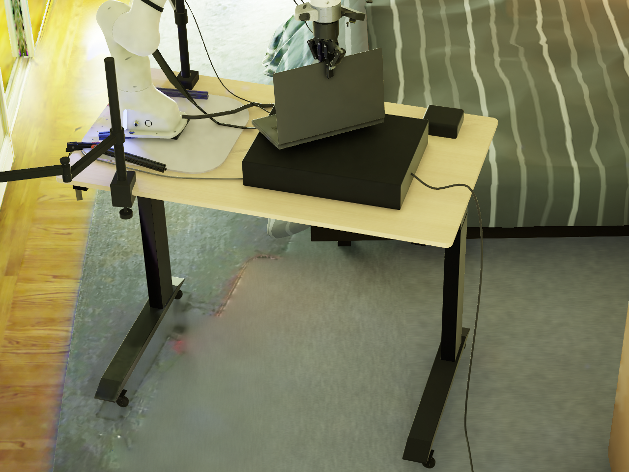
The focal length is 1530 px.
Q: Along the viewing direction, how far away is the laptop located at (x=356, y=88)?
A: 14.6ft
Q: The spot at (x=278, y=114) is how far from the camera?
A: 14.4ft
Q: depth of the spot at (x=337, y=158)
A: 14.7ft
Q: How far is the laptop located at (x=356, y=88) away from the spot at (x=397, y=140)?
A: 0.7ft
Q: In this picture, how far from the camera is the spot at (x=419, y=442)?
A: 16.0ft
Q: Length of the straight line joining the spot at (x=331, y=194) and the spot at (x=419, y=442)?
A: 3.0ft
